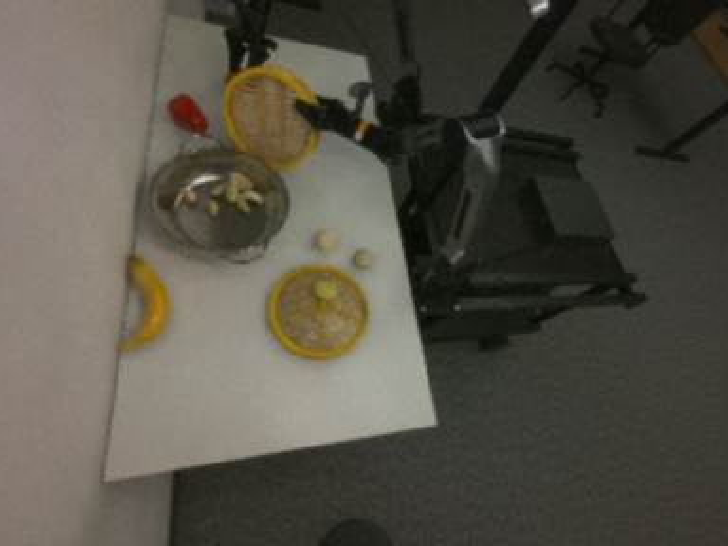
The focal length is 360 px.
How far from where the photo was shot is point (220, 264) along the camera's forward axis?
32.10 inches

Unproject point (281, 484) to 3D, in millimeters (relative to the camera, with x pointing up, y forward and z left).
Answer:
(-746, 1312, 283)

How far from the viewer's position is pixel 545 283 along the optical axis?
104.8 cm

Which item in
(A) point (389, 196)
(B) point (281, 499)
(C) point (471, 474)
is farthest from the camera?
(C) point (471, 474)

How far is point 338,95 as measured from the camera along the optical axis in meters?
1.148

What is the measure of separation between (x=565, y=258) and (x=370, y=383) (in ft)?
2.572

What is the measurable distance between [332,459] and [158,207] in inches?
42.34

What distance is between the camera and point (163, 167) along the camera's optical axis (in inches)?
31.43

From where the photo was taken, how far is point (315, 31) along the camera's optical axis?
246.2 cm

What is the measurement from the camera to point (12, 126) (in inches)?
15.66

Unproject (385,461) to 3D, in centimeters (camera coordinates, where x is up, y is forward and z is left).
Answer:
(-73.9, 142.9, -9.4)

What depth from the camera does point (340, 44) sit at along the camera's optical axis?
97.44 inches

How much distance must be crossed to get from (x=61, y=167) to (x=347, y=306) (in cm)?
52.1

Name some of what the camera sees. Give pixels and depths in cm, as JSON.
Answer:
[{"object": "yellow banana", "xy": [156, 323], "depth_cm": 69.8}, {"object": "bamboo steamer lid", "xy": [296, 327], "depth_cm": 77.1}, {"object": "red bell pepper", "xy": [194, 116], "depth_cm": 89.2}, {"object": "silver pot", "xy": [192, 232], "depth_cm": 82.8}]

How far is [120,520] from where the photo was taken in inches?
28.05

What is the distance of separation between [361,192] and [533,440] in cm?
140.7

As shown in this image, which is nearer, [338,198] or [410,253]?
[338,198]

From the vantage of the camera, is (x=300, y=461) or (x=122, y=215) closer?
(x=122, y=215)
